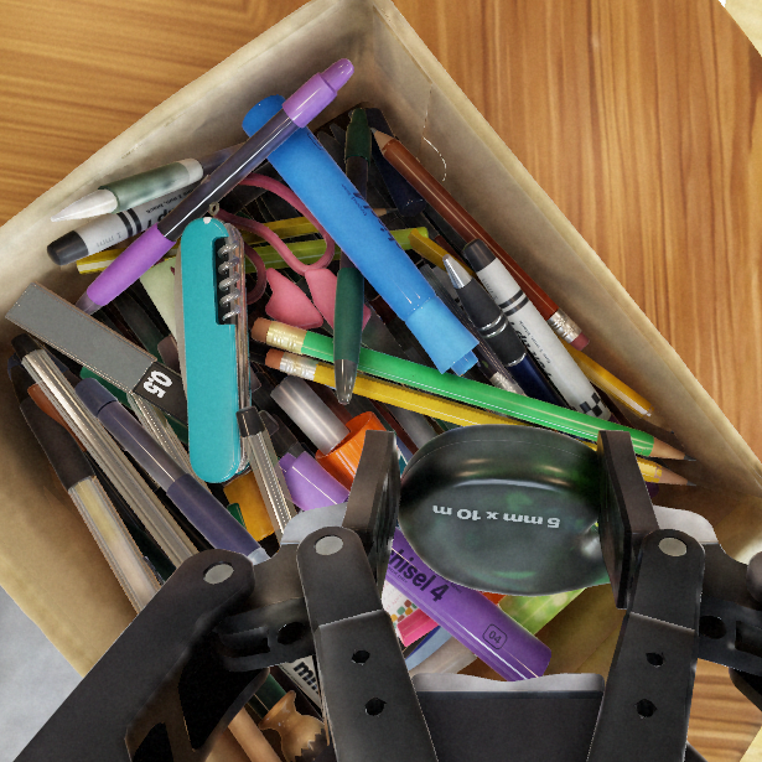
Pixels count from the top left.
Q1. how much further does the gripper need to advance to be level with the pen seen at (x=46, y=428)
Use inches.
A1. It's 2.9 inches.

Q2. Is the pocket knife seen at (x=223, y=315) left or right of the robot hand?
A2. Left, as far as I can tell.

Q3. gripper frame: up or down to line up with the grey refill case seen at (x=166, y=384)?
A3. The gripper should go down.

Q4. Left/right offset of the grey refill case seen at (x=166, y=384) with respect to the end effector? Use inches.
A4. Probably 4.7 inches to the left.

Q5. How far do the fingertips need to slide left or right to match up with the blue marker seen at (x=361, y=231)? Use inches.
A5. Just about 1.8 inches to the left.

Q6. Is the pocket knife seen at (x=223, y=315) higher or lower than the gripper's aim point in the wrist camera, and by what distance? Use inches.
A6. Looks like 0.1 inches up.

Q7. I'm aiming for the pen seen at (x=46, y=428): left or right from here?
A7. Left, that's it.

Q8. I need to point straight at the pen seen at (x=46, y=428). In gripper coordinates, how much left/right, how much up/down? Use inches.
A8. Move 6.3 inches to the left and 1.5 inches down.

